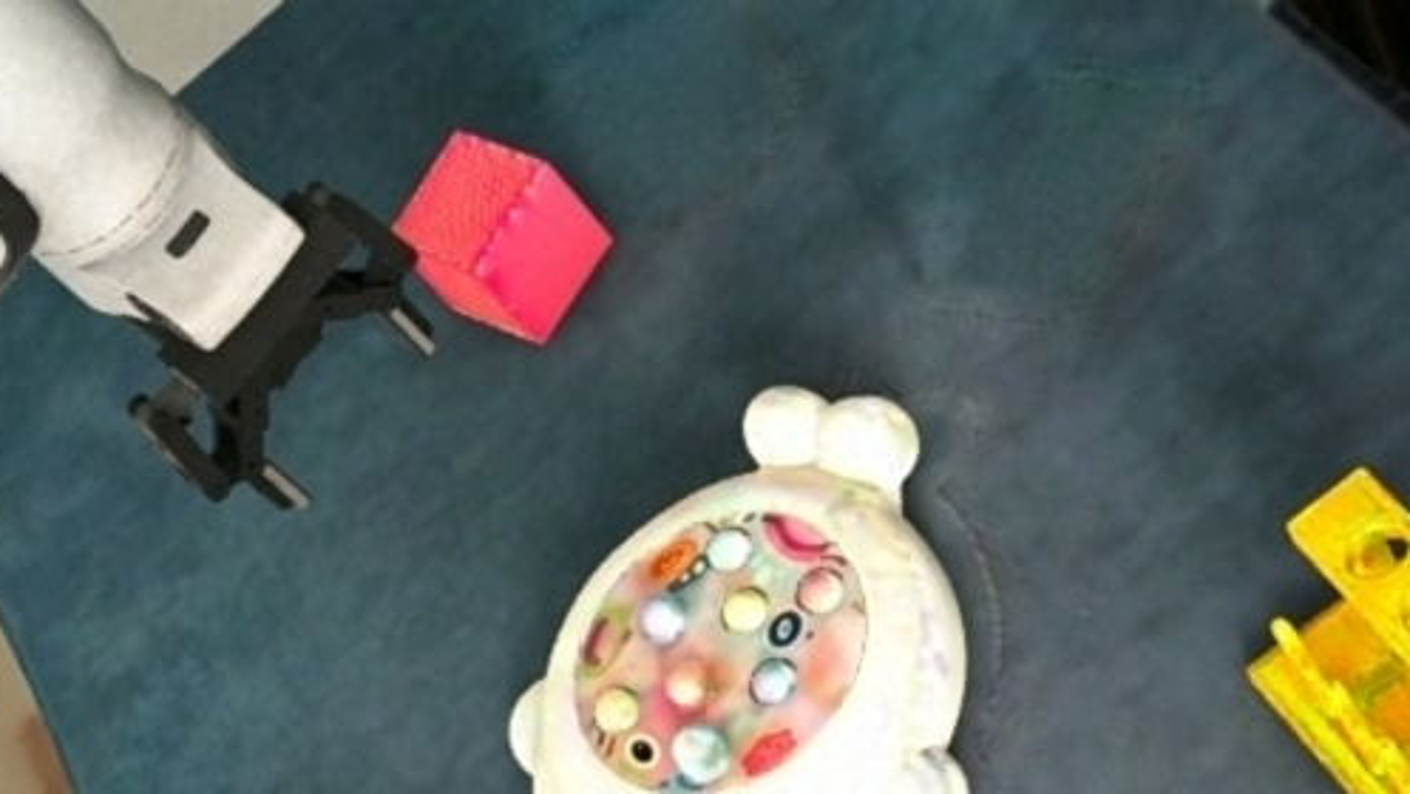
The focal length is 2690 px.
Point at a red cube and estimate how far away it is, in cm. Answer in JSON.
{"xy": [529, 259], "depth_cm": 135.8}
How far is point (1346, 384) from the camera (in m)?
1.152
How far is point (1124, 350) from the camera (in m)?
1.214
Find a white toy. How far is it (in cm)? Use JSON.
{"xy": [764, 744], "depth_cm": 115.0}
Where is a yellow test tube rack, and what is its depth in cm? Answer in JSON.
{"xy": [1400, 710], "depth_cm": 106.2}
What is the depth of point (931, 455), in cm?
123.8
